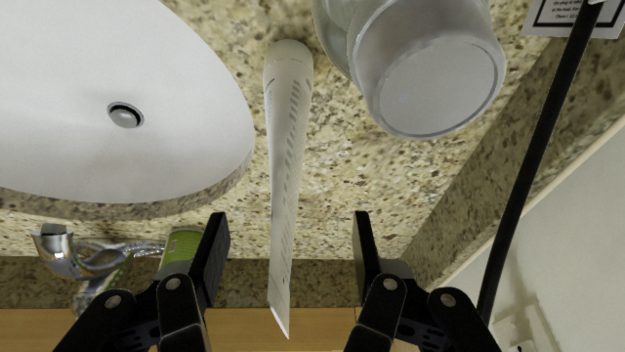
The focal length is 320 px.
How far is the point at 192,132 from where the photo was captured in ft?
1.566

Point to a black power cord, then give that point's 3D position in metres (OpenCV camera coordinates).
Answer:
(505,235), at (0.107, 0.033, 0.177)

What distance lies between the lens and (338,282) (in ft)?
1.690

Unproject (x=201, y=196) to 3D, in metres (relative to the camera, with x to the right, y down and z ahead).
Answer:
(-0.146, 0.026, 0.420)

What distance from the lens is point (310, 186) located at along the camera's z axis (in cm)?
37.9

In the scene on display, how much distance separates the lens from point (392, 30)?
0.076 m

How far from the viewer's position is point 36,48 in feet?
1.255

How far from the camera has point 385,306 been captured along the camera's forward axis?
0.342 feet

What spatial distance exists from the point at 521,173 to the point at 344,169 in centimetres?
19.7

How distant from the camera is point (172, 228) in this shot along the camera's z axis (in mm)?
446

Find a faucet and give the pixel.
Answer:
[107, 275]

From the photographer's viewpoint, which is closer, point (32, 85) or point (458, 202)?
point (458, 202)

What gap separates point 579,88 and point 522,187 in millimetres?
101

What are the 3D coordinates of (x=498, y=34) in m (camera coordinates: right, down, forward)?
(0.139, -0.106, 0.239)

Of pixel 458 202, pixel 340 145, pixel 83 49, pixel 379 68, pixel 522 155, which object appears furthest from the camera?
pixel 83 49

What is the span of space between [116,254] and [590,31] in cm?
52.6

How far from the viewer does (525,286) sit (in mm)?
282

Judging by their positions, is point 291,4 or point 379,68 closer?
point 379,68

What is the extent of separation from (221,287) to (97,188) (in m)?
0.232
